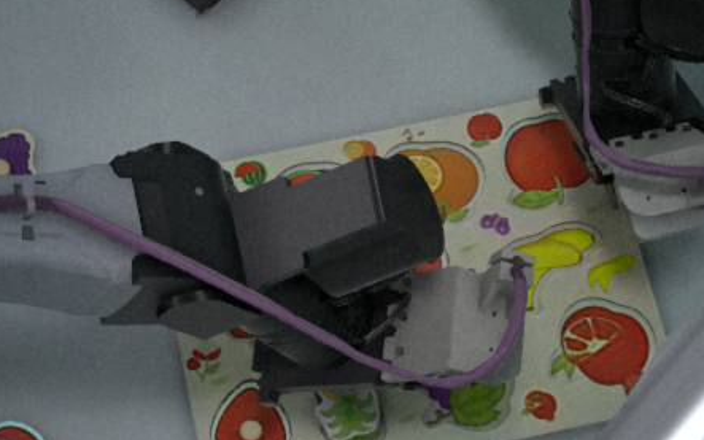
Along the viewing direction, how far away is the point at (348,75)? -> 126.4 cm
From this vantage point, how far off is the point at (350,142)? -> 124.0 cm
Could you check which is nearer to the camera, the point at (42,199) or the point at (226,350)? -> the point at (42,199)
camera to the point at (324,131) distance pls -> 124.9 cm
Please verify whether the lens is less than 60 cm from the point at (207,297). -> no
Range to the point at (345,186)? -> 93.8 cm
